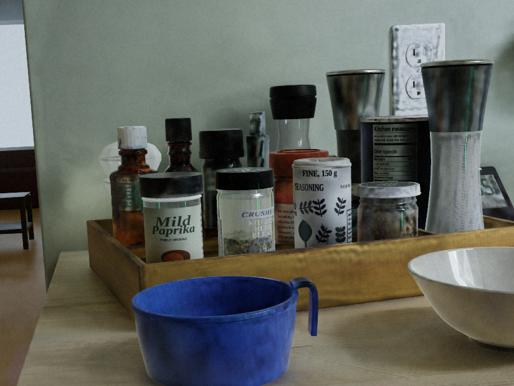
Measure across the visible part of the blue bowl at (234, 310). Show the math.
Physical size ≈ 11.6 cm
Opposite edges: (138, 338), (316, 328)
Size in pixels = √((316 − 138)² + (338 − 328)²) = 178 px
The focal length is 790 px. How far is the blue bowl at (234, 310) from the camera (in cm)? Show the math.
Distance = focal length × physical size ÷ size in pixels = 790 × 11.6 ÷ 178 = 51.5 cm
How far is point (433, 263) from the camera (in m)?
0.591
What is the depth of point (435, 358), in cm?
52.0
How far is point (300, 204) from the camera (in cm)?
65.8
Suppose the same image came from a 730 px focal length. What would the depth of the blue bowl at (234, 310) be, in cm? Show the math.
Distance = focal length × physical size ÷ size in pixels = 730 × 11.6 ÷ 178 = 47.6 cm
